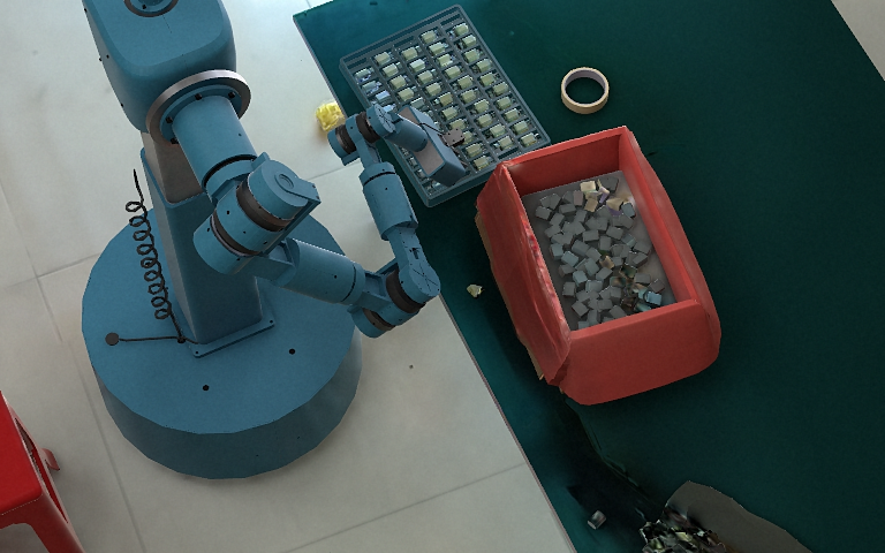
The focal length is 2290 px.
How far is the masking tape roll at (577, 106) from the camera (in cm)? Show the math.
Real size ≈ 8.7 cm
Edge pixels: (561, 91), (608, 91)
Size in the image = 608 - 561 = 47 px
Distance from the camera = focal length × real size / size in the image = 2290 × 8.7 / 47 = 423.9 cm
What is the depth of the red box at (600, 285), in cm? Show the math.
Real size ≈ 45.7 cm
Edge pixels: (548, 146), (640, 391)
Size in the image = √((640 - 548)² + (391 - 146)²) = 262 px
Distance from the camera = focal length × real size / size in the image = 2290 × 45.7 / 262 = 399.4 cm
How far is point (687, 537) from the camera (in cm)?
384.9
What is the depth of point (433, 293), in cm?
382.9
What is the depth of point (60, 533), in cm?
439.1
